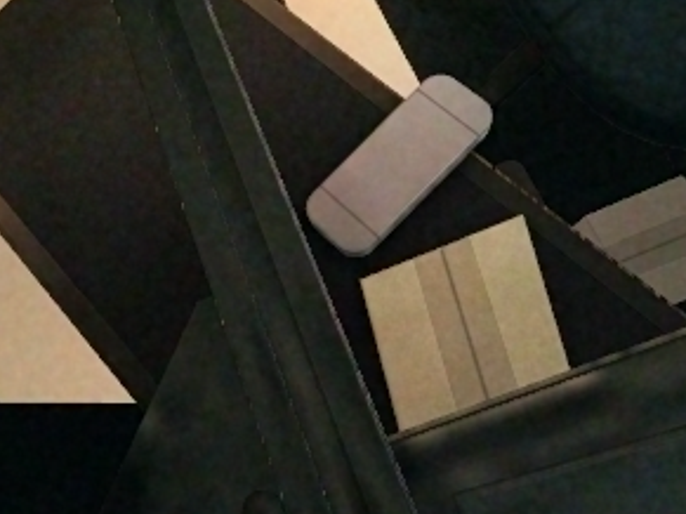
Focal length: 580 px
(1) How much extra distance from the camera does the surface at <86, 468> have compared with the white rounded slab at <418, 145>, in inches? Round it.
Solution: 5 in.
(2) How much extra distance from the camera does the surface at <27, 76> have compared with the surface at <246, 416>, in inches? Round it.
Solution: 8 in.
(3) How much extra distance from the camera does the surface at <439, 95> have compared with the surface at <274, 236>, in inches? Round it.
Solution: 7 in.
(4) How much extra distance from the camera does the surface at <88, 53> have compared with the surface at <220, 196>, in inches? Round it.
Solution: 8 in.
